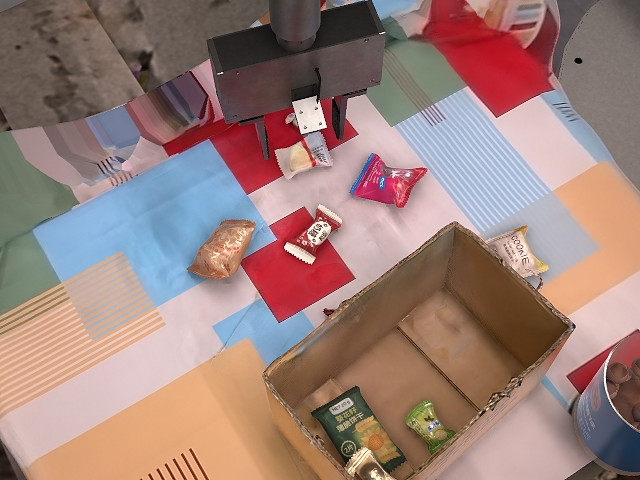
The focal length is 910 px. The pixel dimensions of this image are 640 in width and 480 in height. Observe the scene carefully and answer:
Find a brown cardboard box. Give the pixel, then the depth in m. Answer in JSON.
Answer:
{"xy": [414, 331], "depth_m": 0.946}

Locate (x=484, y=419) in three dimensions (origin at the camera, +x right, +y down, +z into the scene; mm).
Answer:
(147, 160, 809)

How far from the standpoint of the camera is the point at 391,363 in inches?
36.93

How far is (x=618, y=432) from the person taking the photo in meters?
0.80

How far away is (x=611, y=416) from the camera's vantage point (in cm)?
79.3

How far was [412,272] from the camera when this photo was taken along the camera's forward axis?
871 millimetres

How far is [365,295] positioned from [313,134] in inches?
11.58

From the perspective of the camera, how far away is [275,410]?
84.7 cm

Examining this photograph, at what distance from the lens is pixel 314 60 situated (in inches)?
34.04

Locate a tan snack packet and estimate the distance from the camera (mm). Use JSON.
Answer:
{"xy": [219, 248], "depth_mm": 963}

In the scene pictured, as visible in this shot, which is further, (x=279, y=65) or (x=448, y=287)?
(x=448, y=287)

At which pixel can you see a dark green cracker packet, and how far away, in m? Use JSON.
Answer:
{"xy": [346, 423], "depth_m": 0.892}

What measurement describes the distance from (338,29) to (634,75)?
0.58m

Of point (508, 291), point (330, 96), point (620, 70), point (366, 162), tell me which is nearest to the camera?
point (508, 291)

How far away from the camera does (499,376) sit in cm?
92.6

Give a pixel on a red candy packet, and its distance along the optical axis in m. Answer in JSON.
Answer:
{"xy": [329, 223], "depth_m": 1.004}

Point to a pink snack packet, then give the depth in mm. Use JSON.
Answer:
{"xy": [373, 173], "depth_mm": 1022}

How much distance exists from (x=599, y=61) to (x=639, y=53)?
59mm

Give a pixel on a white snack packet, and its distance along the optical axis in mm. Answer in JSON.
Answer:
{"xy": [308, 149], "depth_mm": 1056}

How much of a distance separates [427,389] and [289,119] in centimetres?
36.4

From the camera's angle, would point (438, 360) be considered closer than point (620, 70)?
Yes

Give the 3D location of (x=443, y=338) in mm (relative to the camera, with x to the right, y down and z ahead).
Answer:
(128, 102, 944)

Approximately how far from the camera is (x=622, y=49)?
1281mm
